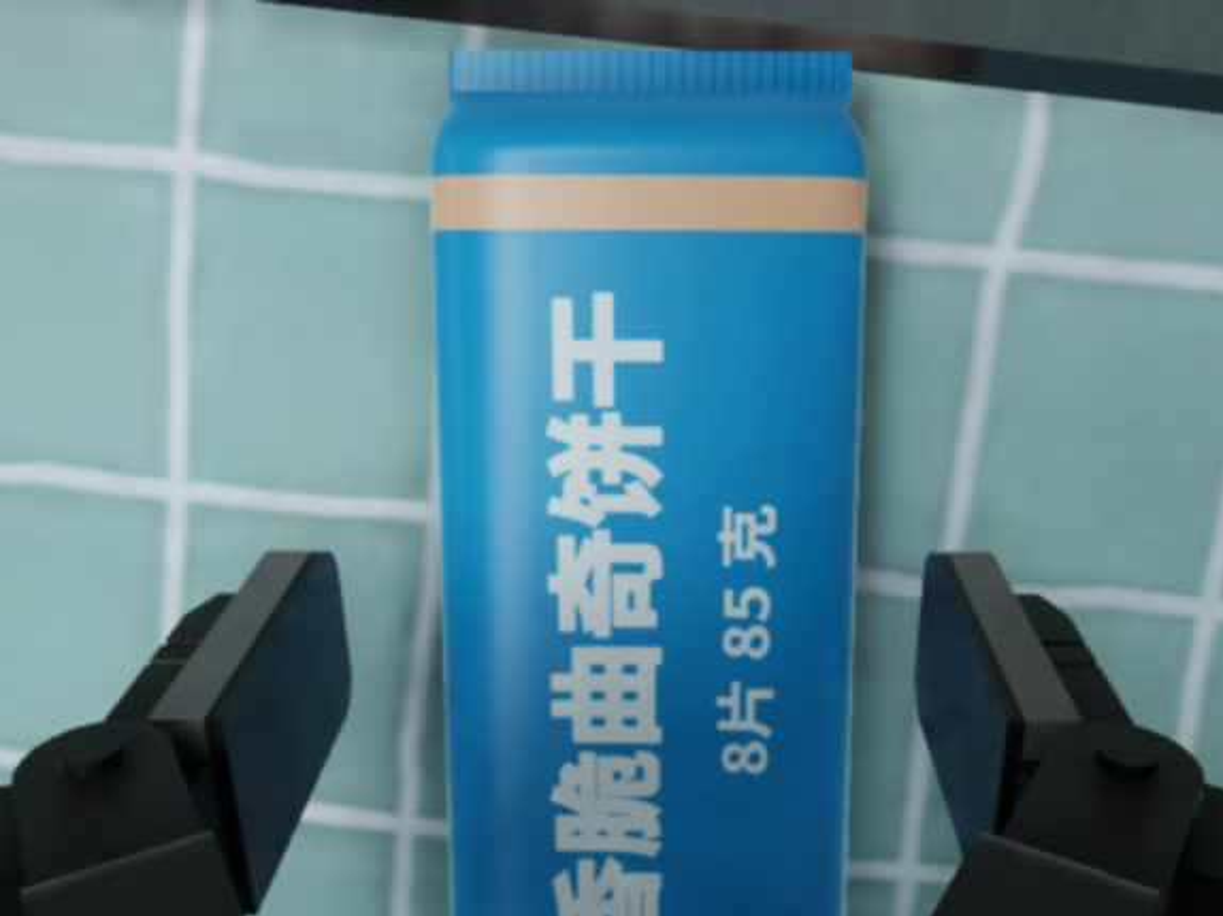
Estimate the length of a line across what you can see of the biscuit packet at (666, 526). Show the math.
Real size ≈ 5.1 cm
Endpoints: (439, 525), (856, 528)
Size in pixels = √((856 − 439)² + (528 − 525)²) = 417 px
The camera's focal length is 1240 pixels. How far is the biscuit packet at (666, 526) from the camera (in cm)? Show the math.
Depth = focal length × real size ÷ size in pixels = 1240 × 5.1 ÷ 417 = 15.2 cm
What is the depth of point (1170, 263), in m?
0.176
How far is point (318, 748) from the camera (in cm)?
13.7
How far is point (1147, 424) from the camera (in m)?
0.180
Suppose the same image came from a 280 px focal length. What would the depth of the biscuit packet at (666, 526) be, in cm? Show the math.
Depth = focal length × real size ÷ size in pixels = 280 × 5.1 ÷ 417 = 3.4 cm
